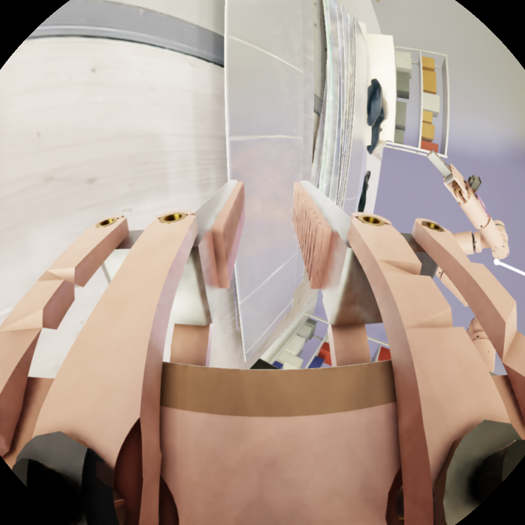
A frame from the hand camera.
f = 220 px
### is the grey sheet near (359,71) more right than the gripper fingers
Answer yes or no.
yes

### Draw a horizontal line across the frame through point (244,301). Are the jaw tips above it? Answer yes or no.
yes

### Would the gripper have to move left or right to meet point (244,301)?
left

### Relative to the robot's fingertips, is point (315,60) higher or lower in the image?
higher

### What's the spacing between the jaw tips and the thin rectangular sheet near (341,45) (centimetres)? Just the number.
25.8

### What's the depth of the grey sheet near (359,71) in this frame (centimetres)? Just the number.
21.4

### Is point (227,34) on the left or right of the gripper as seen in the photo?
left

